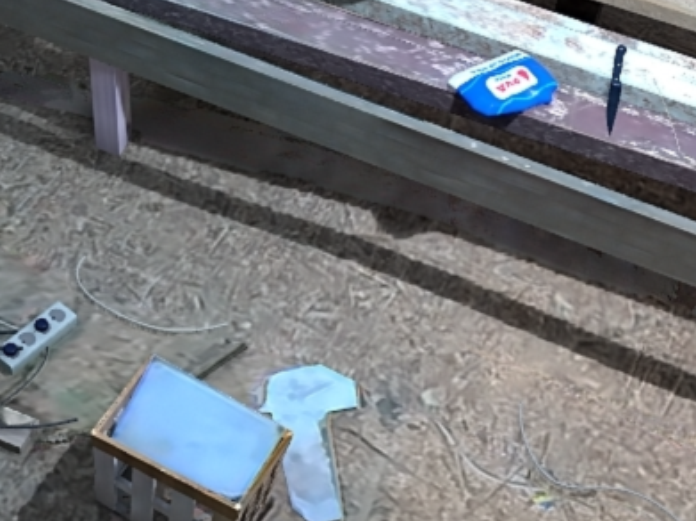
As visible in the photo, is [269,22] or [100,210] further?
[100,210]

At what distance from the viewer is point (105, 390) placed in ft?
9.703

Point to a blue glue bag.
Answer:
[515,82]

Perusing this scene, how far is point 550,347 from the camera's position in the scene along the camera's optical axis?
9.968 feet

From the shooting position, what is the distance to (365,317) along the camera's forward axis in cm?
306.5

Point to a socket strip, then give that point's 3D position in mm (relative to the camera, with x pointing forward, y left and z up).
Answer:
[50, 319], at (3013, 597, -117)

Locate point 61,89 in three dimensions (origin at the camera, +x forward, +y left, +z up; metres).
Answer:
(3.402, 0.654, 0.390)

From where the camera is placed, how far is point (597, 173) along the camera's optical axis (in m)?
3.185

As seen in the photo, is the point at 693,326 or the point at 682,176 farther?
the point at 693,326

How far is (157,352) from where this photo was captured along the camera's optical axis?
303.3 cm

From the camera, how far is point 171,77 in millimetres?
2895

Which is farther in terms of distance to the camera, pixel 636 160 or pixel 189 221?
pixel 189 221

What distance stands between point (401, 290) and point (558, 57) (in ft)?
1.978

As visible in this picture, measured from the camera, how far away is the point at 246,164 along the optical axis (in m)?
3.259

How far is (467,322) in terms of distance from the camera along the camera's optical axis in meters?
3.058

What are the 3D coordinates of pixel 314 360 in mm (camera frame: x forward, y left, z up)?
(3016, 68, -201)

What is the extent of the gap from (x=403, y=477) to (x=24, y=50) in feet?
4.566

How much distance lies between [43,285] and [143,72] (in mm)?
514

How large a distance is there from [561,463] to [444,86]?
2.566 feet
